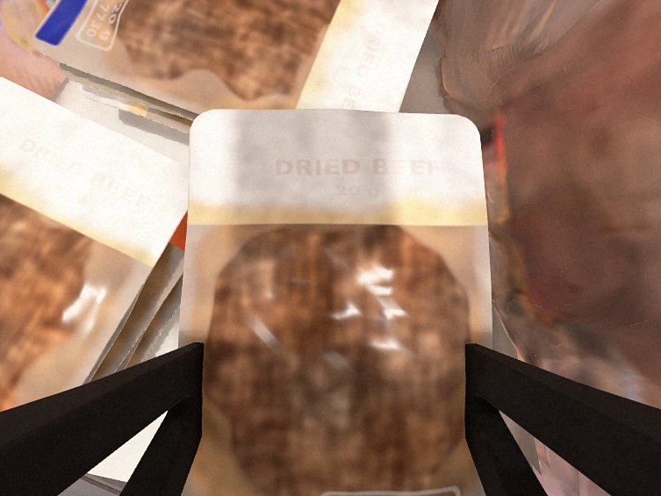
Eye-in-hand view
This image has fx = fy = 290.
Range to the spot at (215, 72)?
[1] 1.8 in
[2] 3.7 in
[2]
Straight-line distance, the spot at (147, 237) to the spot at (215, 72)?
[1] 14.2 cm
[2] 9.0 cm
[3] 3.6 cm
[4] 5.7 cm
[4]
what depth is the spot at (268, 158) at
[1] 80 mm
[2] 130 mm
[1]
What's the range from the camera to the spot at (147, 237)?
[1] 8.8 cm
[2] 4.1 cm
[1]
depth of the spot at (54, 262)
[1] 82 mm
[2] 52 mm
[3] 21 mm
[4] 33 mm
[1]
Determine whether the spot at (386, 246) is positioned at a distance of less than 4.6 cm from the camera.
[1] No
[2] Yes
[1]
